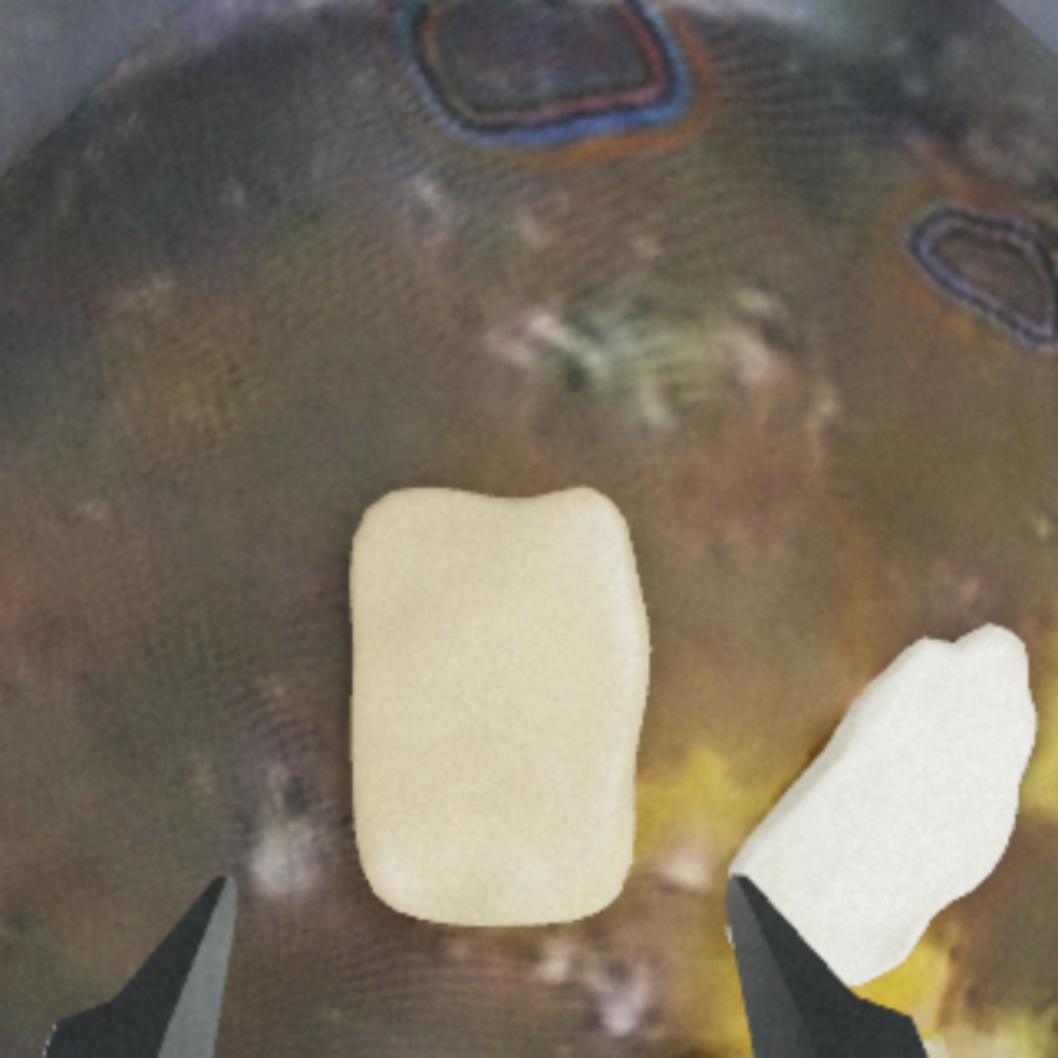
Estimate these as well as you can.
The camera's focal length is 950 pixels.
The width across the cream slab at pixel <472, 726> works out to 1.9 inches.
Straight-line distance, the battered slice at pixel <940, 706> to the cream slab at pixel <472, 726>: 3.4 inches.
The depth at the battered slice at pixel <940, 706> is 6.2 inches.
